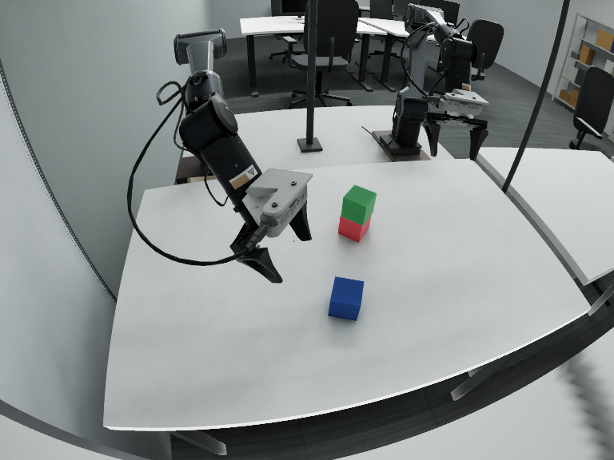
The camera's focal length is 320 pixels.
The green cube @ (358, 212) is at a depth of 60 cm.
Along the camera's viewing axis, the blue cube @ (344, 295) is 50 cm out.
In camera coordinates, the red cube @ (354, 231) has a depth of 64 cm.
